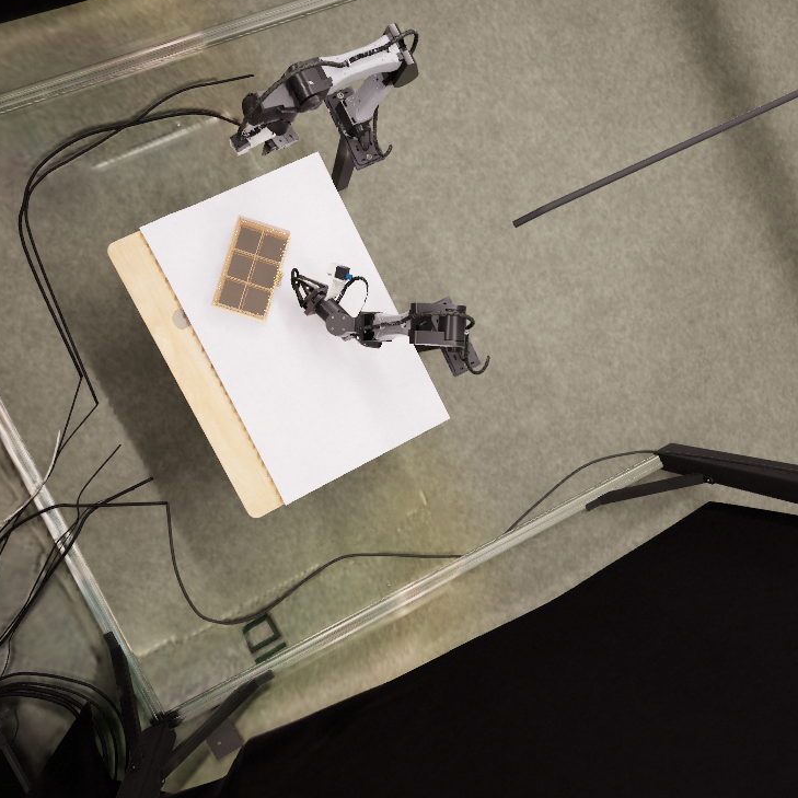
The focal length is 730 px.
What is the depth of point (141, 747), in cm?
214.5
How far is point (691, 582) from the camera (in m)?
2.128
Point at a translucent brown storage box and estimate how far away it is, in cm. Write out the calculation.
Position in the image: (247, 299)
Endpoints: (239, 315), (267, 223)
Size in the image = sqrt((267 - 239)^2 + (315 - 223)^2) = 96 px
Physical size ≈ 24.0 cm
Depth = focal length * physical size / size in the image = 730 * 24.0 / 96 = 182.5 cm
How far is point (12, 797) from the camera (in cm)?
217.1
